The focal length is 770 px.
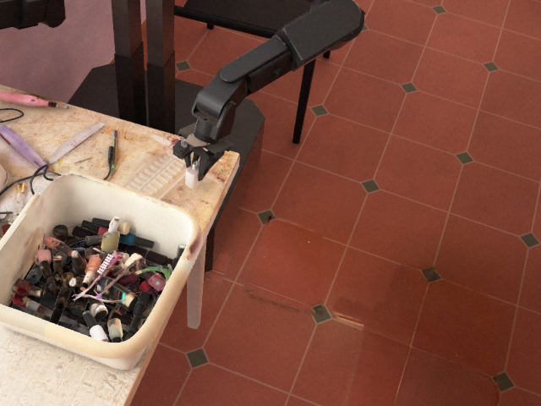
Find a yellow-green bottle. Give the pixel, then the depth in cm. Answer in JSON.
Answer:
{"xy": [112, 234], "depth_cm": 150.1}

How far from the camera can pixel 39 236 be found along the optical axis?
1496mm

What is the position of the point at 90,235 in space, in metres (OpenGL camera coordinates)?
(-0.367, -0.066, -1.555)

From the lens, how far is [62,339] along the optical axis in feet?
4.217

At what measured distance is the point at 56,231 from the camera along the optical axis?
5.040ft

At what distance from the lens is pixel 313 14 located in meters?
1.552

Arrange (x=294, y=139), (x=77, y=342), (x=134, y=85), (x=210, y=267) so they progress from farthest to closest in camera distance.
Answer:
1. (x=294, y=139)
2. (x=210, y=267)
3. (x=134, y=85)
4. (x=77, y=342)

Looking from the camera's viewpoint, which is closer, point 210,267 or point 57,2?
point 57,2

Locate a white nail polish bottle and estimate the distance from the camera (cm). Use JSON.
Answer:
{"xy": [100, 335], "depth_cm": 138.6}

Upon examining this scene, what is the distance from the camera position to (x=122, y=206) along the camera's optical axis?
4.983 feet

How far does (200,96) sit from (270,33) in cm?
98.2

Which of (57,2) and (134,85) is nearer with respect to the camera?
(57,2)

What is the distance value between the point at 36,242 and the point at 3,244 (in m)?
0.113

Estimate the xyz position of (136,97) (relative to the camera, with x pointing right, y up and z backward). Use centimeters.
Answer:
(-38.4, 30.2, -219.4)

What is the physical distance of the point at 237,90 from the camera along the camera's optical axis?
154.3 centimetres

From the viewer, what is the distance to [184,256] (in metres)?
1.405

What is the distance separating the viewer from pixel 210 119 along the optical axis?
156.0cm

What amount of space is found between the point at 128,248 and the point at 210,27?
1766mm

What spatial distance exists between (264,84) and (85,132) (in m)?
0.447
